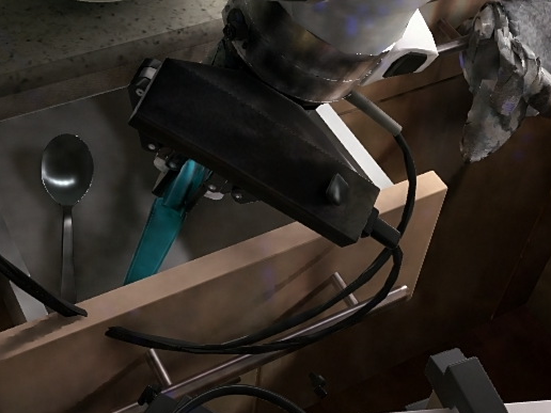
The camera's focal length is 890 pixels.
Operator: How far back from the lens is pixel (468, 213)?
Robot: Estimated at 108.2 cm.
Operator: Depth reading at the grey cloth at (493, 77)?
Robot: Around 85.7 cm.
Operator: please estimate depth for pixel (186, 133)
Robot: Roughly 44.8 cm from the viewpoint.
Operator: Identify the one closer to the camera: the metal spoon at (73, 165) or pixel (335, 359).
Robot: The nearer one is the metal spoon at (73, 165).
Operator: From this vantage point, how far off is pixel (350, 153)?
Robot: Pixel (350, 153) sits about 62.1 cm away.
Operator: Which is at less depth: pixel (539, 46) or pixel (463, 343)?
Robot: Pixel (539, 46), I think.
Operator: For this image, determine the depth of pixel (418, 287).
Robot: I'd estimate 116.2 cm.
